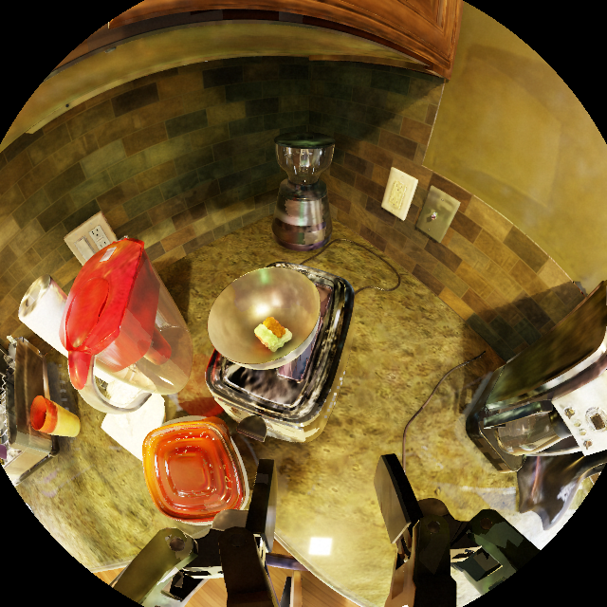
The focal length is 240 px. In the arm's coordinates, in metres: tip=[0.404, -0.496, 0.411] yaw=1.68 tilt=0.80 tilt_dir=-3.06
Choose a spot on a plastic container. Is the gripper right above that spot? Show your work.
Plastic container: at (190, 458)
Where the gripper would land: (304, 453)
Gap right in the image ≈ -0.166 m
Gap up in the image ≈ -0.022 m
Image right, in the arm's axes = (cos(yaw), sin(yaw)) = (cos(1.68), sin(1.68)) = (-0.109, 0.994)
Image up, in the arm's axes = (-sin(yaw), cos(yaw)) = (-0.994, -0.109)
Move = gap right × image right + gap up × image up = -0.166 × (-0.109, 0.994) + (-0.022) × (-0.994, -0.109) = (0.040, -0.163) m
New position = tip + move = (0.404, -0.496) + (0.040, -0.163) = (0.444, -0.659) m
Distance to move = √(0.040² + (-0.163)²) = 0.168 m
Lined up (within 0.02 m)? 0.168 ≥ 0.02, so no
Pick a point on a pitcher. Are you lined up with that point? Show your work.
Pitcher: at (156, 358)
Where the gripper would land: (304, 453)
Gap right in the image ≈ -0.223 m
Gap up in the image ≈ 0.113 m
Image right, in the arm's axes = (cos(yaw), sin(yaw)) = (cos(1.68), sin(1.68)) = (-0.109, 0.994)
Image up, in the arm's axes = (-sin(yaw), cos(yaw)) = (-0.994, -0.109)
Move = gap right × image right + gap up × image up = -0.223 × (-0.109, 0.994) + 0.113 × (-0.994, -0.109) = (-0.088, -0.234) m
New position = tip + move = (0.404, -0.496) + (-0.088, -0.234) = (0.316, -0.730) m
Distance to move = √((-0.088)² + (-0.234)²) = 0.250 m
Lined up (within 0.02 m)? 0.250 ≥ 0.02, so no
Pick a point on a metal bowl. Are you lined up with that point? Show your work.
Metal bowl: at (282, 299)
Where the gripper would land: (304, 453)
Gap right in the image ≈ -0.034 m
Gap up in the image ≈ 0.183 m
Image right, in the arm's axes = (cos(yaw), sin(yaw)) = (cos(1.68), sin(1.68)) = (-0.109, 0.994)
Image up, in the arm's axes = (-sin(yaw), cos(yaw)) = (-0.994, -0.109)
Move = gap right × image right + gap up × image up = -0.034 × (-0.109, 0.994) + 0.183 × (-0.994, -0.109) = (-0.178, -0.054) m
New position = tip + move = (0.404, -0.496) + (-0.178, -0.054) = (0.226, -0.550) m
Distance to move = √((-0.178)² + (-0.054)²) = 0.186 m
Lined up (within 0.02 m)? 0.186 ≥ 0.02, so no
